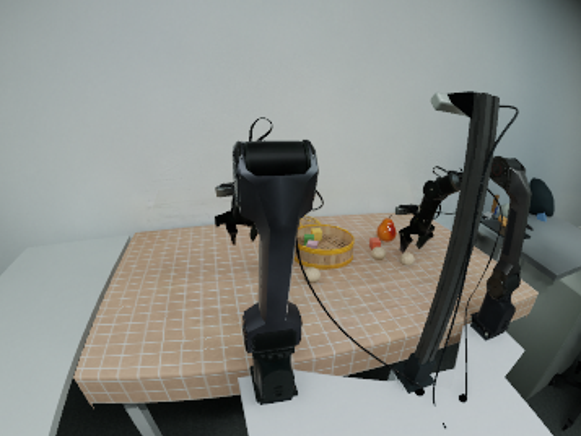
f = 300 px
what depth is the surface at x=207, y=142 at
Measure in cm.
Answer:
116.3 cm.
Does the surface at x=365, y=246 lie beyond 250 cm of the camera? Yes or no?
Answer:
No.
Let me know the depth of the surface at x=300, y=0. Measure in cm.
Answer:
103.6 cm.
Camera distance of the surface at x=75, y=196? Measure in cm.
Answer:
107.5 cm.
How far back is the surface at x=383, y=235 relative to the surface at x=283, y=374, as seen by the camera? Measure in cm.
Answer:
67.4 cm.
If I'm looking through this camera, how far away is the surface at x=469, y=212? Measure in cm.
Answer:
39.7 cm.
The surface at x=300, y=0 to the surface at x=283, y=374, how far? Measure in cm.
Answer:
129.6 cm.
